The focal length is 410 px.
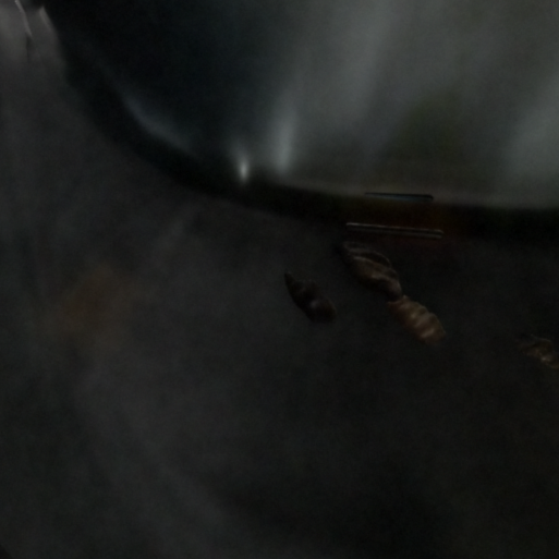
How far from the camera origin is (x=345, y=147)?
0.403ft

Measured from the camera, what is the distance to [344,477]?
0.070 meters

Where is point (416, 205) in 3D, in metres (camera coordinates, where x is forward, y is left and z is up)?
(0.128, -0.040, 0.022)

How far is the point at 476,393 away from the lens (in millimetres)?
85

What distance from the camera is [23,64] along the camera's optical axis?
0.359 feet

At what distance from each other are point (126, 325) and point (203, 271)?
2.5 centimetres

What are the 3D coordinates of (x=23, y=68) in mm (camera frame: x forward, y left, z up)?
(109, 70, 57)

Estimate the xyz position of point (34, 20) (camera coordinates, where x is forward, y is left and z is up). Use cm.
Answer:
(12.1, 7.4, 7.8)

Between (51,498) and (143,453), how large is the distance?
0.016 m

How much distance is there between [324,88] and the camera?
11.4cm

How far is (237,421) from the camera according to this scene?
7.5cm

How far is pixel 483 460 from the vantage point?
0.074 meters

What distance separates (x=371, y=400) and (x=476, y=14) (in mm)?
93

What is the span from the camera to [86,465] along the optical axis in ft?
0.200

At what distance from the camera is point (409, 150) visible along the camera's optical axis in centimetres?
12.2
